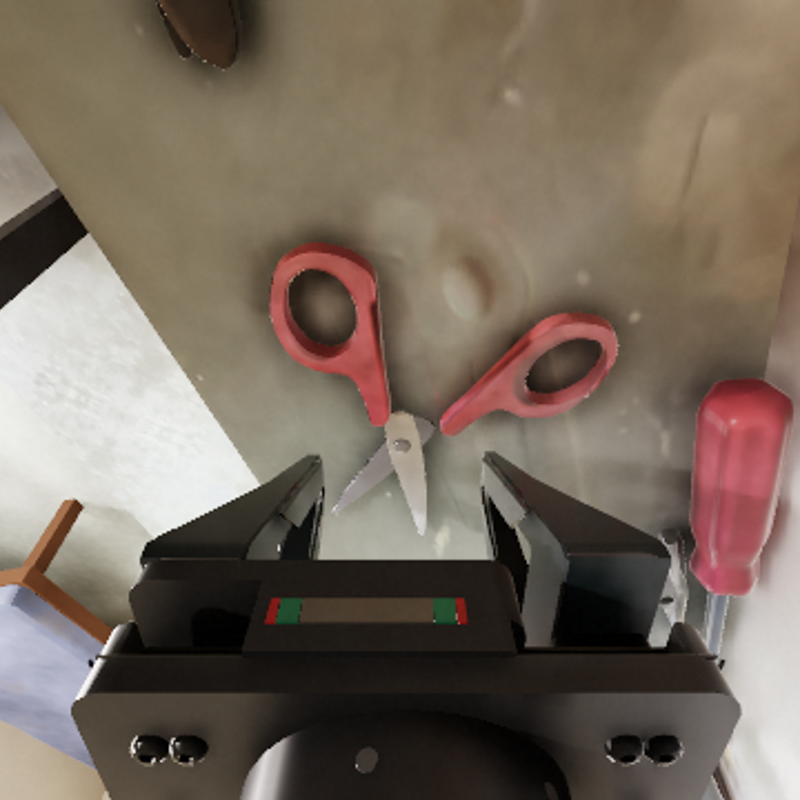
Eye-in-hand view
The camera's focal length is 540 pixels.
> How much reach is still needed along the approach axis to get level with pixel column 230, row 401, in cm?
Estimated 1.3 cm.
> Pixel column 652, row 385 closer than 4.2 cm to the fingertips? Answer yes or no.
no
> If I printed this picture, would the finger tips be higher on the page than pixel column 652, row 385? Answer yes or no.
No.
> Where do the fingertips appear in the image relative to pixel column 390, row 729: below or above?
The fingertips appear above pixel column 390, row 729 in the image.
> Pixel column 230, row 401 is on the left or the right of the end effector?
I'd say left.
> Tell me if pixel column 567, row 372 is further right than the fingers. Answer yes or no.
yes
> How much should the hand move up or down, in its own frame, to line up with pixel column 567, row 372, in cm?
You'd move 3.4 cm up.
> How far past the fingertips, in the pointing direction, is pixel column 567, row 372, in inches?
Still 0.3 in.
